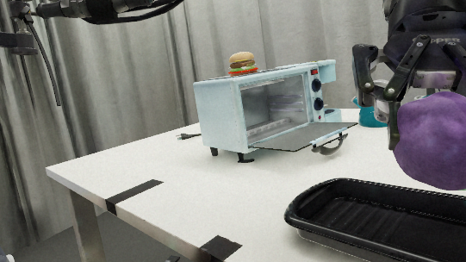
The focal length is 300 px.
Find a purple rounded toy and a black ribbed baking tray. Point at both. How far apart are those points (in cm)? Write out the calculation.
Purple rounded toy: at (444, 129), depth ~ 19.7 cm
Black ribbed baking tray: at (338, 212), depth ~ 43.0 cm
Gap in the image plane ~ 13.8 cm
Depth gap = 43.0 - 19.7 = 23.3 cm
Total distance = sqrt(gap in the image plane**2 + depth gap**2) = sqrt(13.8**2 + 23.3**2) = 27.1 cm
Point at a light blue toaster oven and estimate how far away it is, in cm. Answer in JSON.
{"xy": [233, 117], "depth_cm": 69.8}
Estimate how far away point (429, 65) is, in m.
0.26
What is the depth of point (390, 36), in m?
0.30
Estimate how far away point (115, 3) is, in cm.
19.6
